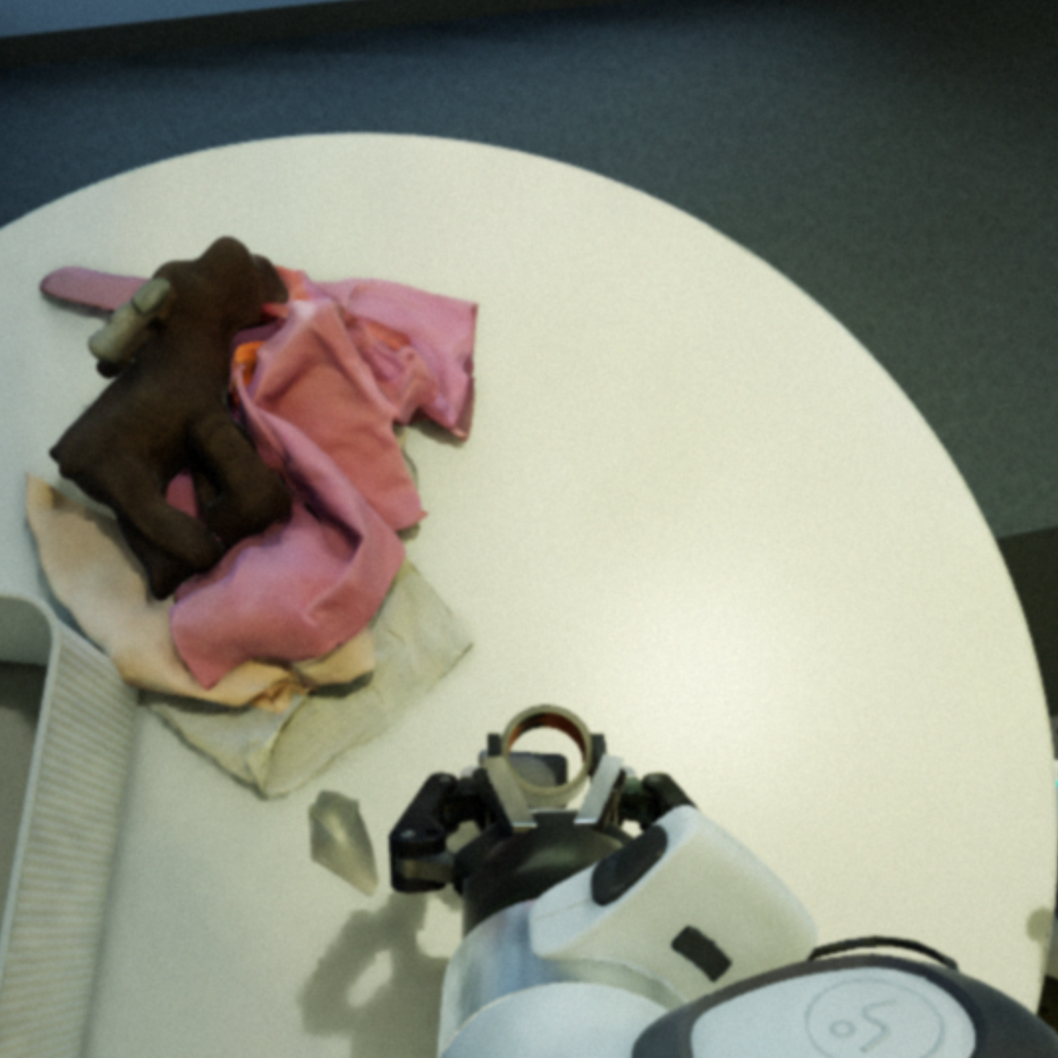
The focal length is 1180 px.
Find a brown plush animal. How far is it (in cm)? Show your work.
Position in the image: (149, 411)
Edge pixels: (118, 306), (279, 516)
Span in pixels = √((279 - 118)² + (516 - 306)²) = 265 px
Physical span ≈ 15.9 cm
Distance = focal length × physical span / span in pixels = 1180 × 15.9 / 265 = 70.8 cm
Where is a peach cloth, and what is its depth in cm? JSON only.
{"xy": [121, 622], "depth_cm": 73.2}
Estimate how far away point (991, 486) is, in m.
1.924
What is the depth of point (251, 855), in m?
0.744
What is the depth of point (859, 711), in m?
0.752
